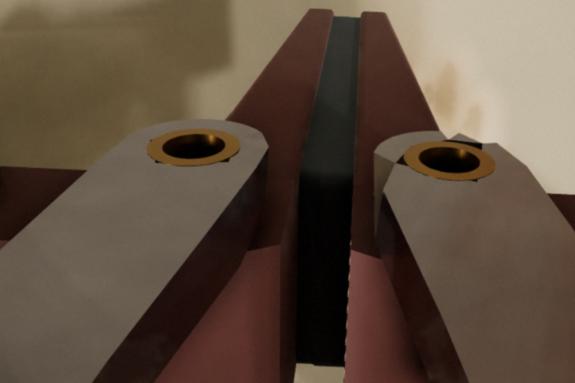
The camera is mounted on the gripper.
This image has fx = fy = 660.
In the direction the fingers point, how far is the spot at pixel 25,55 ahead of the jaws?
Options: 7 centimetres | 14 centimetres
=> 7 centimetres
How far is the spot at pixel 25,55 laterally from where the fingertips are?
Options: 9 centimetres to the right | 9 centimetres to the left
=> 9 centimetres to the left
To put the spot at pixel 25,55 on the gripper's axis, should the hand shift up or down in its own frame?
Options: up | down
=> down
